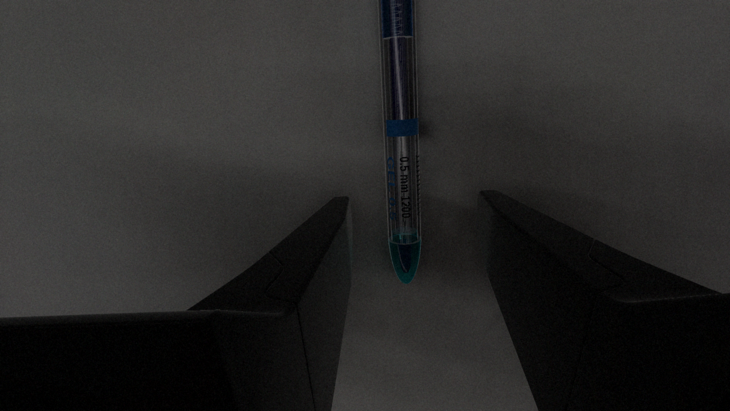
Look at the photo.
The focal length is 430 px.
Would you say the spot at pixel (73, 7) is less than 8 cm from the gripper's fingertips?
no
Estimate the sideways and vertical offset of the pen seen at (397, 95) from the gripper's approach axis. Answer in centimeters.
left 0.4 cm, up 2.5 cm
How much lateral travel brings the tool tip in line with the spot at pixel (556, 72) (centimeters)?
right 4.2 cm
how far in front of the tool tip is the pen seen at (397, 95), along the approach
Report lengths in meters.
0.021 m
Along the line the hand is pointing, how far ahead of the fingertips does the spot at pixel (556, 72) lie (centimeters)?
3.2 cm
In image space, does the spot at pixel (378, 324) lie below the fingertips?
yes
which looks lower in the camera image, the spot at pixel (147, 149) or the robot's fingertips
the robot's fingertips
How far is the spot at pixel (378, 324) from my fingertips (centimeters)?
5.4 cm
